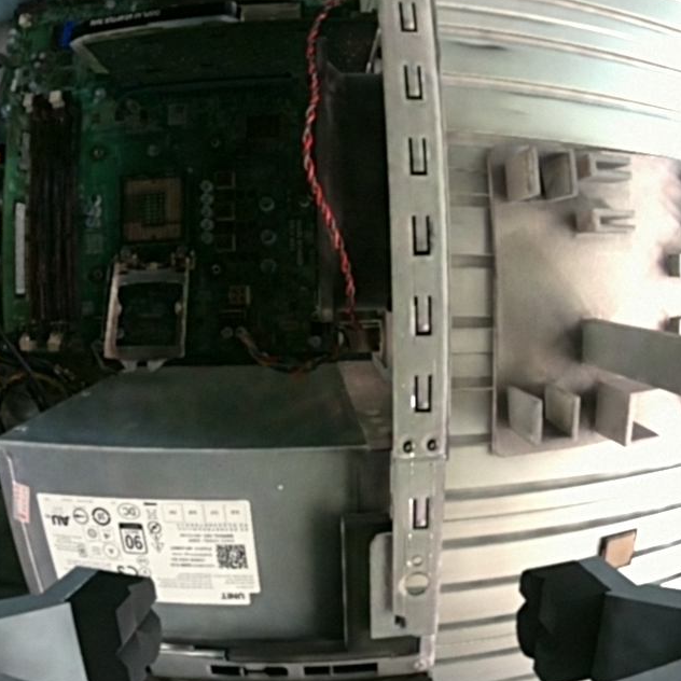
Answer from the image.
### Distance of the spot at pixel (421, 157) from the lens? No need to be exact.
0.13 m

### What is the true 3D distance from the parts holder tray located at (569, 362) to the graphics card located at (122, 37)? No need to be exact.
0.33 m

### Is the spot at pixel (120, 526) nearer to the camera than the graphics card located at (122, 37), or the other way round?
the spot at pixel (120, 526)

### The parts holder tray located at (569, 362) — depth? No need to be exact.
0.32 m

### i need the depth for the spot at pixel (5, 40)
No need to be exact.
0.26 m

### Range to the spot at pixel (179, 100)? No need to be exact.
0.27 m

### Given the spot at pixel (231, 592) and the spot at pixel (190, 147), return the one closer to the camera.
the spot at pixel (231, 592)

